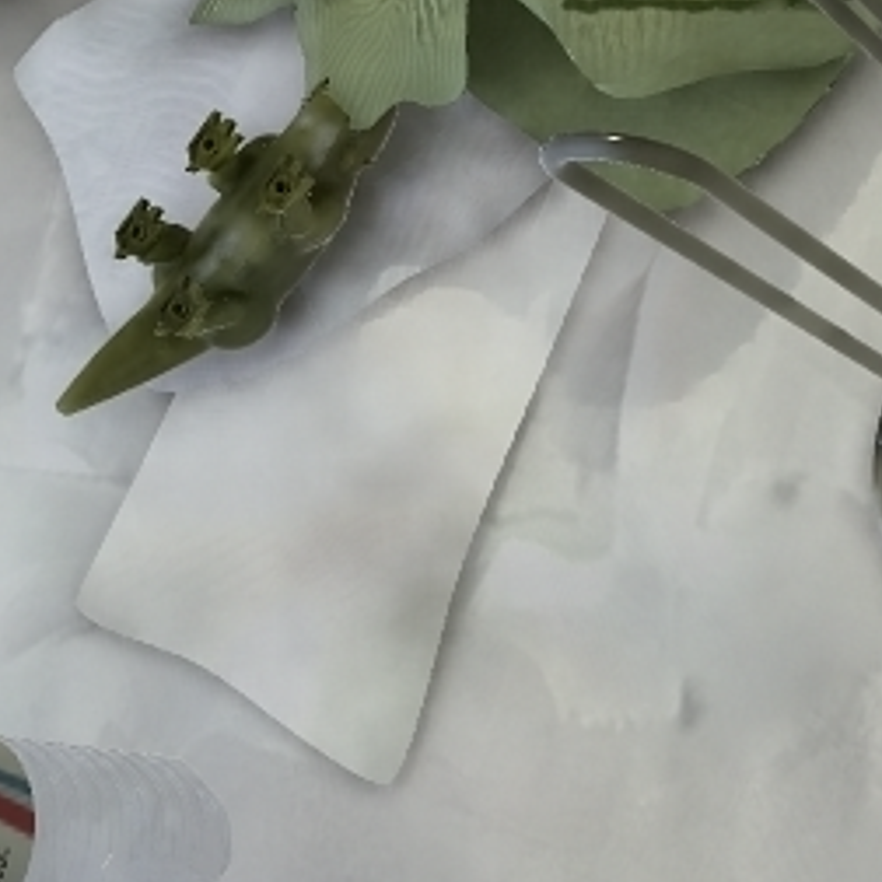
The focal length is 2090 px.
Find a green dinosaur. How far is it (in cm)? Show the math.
Location: (201, 288)
Endpoints: (112, 398), (328, 81)
Size in pixels = √((328 - 112)² + (398 - 81)²) = 384 px
Physical size ≈ 13.5 cm
Depth = focal length · physical size / size in pixels = 2090 · 13.5 / 384 = 73.5 cm
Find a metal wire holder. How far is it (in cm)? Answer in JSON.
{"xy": [561, 166], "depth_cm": 38.2}
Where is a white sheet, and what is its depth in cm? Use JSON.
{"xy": [320, 537], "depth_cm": 71.8}
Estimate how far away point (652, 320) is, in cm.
68.5
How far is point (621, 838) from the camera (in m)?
0.634
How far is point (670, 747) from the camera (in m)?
0.636
